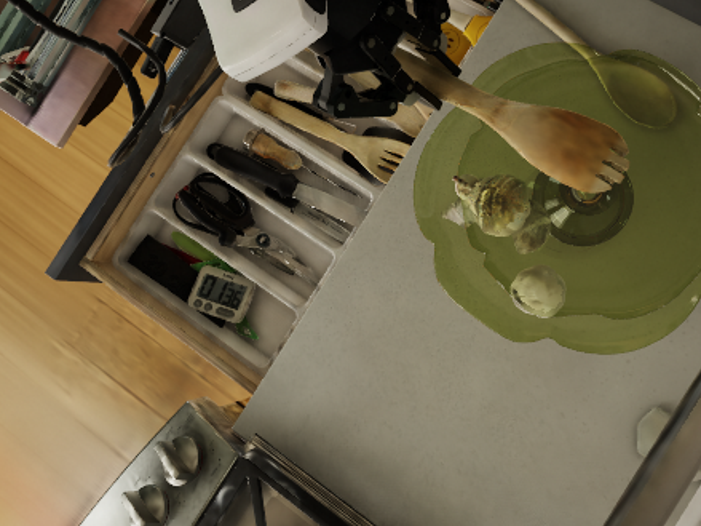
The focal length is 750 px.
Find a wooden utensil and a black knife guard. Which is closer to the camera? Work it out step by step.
Wooden utensil: pixel (577, 146), depth ~ 54.2 cm
Black knife guard: pixel (163, 267), depth ~ 106.5 cm
Comparison: 54.2 < 106.5
Answer: wooden utensil
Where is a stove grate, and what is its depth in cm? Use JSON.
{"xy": [256, 472], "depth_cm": 81.6}
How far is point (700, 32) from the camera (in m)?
0.836
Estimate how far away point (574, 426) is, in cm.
80.2
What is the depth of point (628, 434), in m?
0.791
